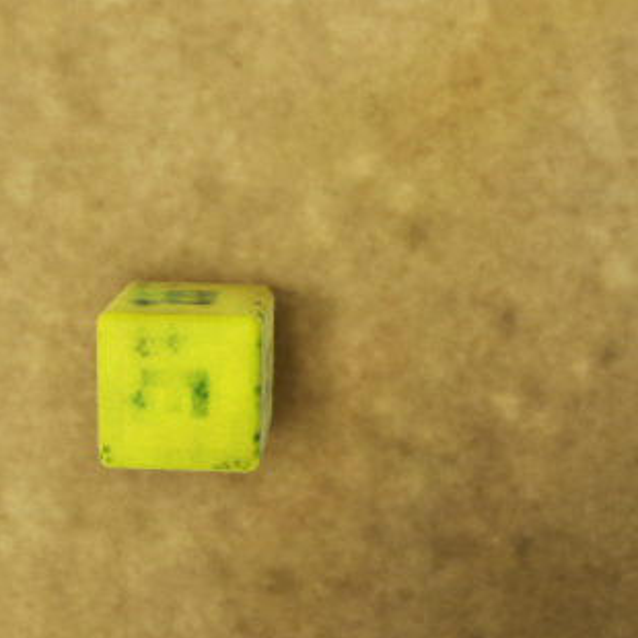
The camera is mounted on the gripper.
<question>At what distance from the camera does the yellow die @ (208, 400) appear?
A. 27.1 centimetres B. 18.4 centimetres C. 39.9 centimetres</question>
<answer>A. 27.1 centimetres</answer>
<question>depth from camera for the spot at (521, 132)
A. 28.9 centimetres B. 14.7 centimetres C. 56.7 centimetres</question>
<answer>A. 28.9 centimetres</answer>
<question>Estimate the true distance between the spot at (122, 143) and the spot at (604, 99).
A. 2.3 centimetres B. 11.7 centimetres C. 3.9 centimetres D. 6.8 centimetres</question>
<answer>B. 11.7 centimetres</answer>
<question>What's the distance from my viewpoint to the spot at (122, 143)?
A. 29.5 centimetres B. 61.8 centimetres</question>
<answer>A. 29.5 centimetres</answer>
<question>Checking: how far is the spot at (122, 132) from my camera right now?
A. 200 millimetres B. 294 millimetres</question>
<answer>B. 294 millimetres</answer>
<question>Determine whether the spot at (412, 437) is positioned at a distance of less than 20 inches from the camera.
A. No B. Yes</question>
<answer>B. Yes</answer>
